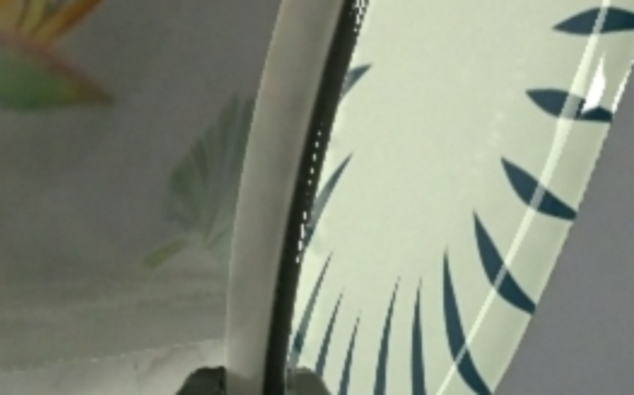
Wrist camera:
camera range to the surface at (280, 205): 4 inches.
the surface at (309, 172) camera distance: 4 inches.
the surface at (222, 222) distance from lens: 11 inches.
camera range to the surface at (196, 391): 5 inches.
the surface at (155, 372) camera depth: 11 inches.
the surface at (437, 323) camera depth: 9 inches.
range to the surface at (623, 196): 18 inches.
